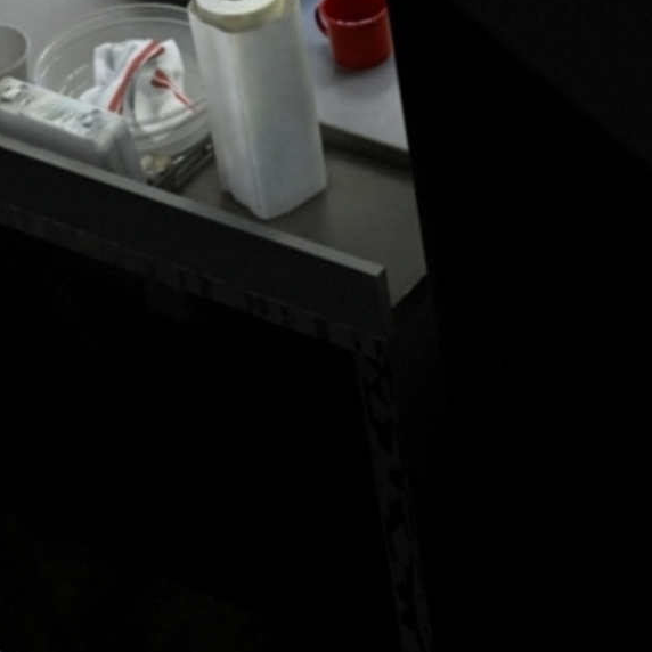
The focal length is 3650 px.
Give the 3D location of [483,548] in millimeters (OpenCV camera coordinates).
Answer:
(193, 273, 4477)

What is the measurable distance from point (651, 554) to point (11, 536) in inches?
58.76

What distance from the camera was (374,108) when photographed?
184.00 inches

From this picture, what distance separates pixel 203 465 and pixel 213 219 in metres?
0.694

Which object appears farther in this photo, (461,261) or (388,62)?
(388,62)

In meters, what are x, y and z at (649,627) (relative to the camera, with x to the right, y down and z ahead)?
(0.386, 0.360, 4.373)

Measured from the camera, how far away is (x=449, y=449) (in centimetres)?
453.0

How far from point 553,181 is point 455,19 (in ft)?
0.701

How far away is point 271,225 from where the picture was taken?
450.9 cm

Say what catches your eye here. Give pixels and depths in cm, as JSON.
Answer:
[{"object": "white paper towel roll", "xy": [245, 30], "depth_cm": 438.9}]

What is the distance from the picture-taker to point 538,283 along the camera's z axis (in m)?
4.098

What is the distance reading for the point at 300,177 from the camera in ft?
14.800

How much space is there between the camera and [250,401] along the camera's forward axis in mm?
4838

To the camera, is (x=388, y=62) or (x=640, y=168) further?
(x=388, y=62)

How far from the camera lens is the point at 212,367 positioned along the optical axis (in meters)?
4.841

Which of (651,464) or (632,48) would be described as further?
(651,464)

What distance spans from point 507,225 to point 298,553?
3.415 ft

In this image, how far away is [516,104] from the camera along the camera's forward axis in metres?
3.933
